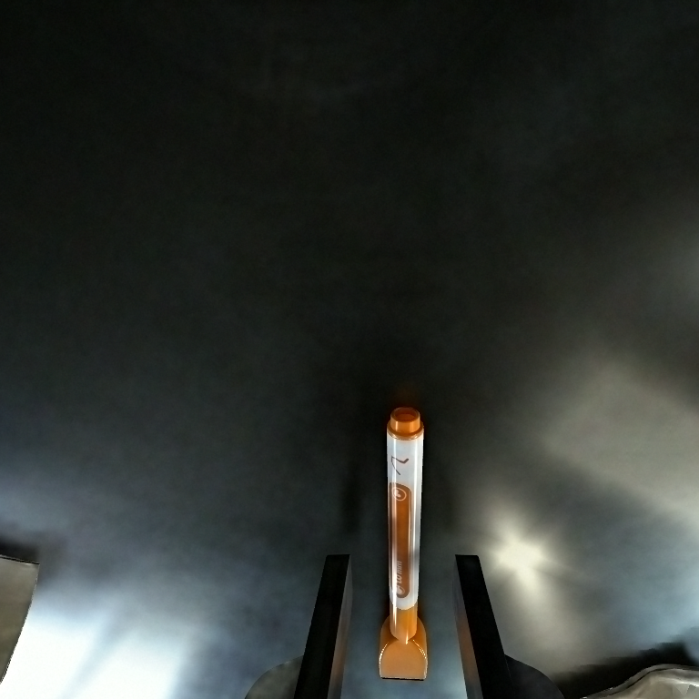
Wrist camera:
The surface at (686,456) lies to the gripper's right.
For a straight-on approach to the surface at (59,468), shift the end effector 10.8cm to the left and 3.4cm up.
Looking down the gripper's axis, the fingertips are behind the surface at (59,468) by 0.8cm.
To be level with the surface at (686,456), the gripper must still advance 1.0cm.
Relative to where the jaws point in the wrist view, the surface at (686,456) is 3.7cm up.
